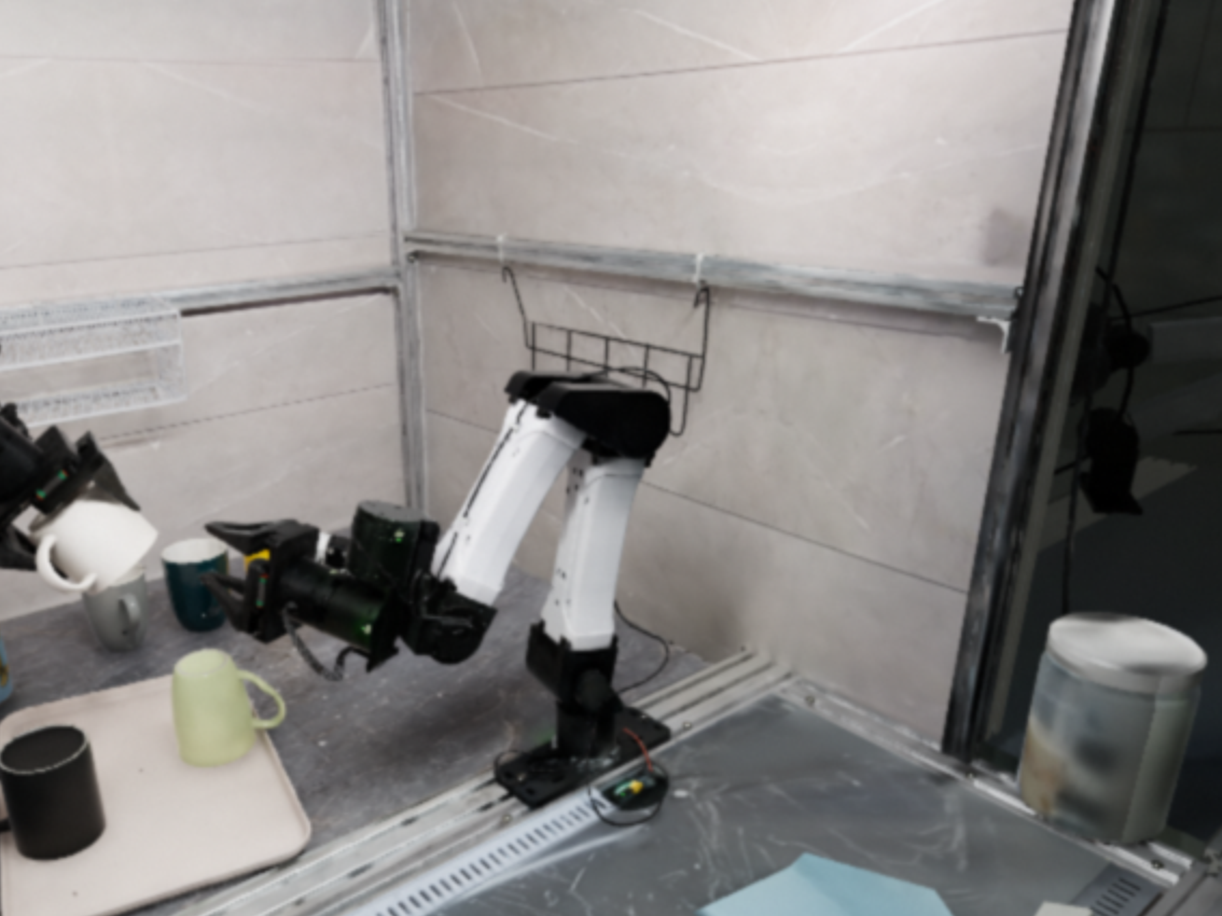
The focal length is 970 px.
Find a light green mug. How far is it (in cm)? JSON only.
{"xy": [218, 699], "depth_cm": 100.6}
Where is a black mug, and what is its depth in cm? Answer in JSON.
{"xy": [35, 757], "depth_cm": 88.8}
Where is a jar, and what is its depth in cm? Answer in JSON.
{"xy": [1136, 675], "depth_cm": 82.1}
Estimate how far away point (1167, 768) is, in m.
0.850
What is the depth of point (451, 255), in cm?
154.8
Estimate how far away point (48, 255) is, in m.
1.307
